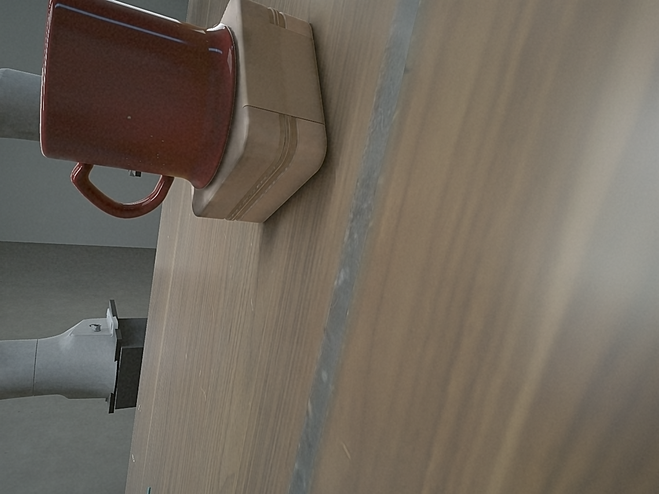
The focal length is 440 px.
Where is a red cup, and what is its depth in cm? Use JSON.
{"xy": [134, 102], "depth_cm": 20.1}
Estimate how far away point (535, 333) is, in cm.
12.5
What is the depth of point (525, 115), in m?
0.132
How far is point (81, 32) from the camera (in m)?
0.187
